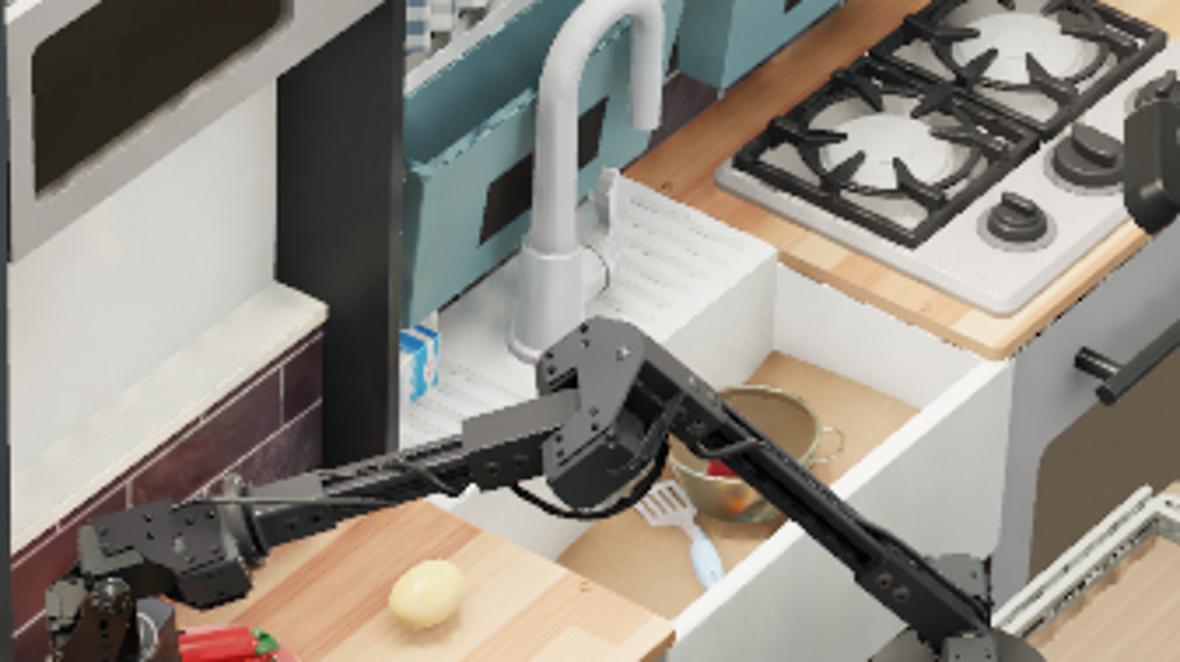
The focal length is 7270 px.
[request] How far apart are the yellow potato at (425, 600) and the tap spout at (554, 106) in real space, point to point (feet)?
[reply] Approximately 1.0 ft
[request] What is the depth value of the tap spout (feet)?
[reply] Approximately 13.5 ft
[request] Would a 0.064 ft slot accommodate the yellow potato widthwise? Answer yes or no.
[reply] No
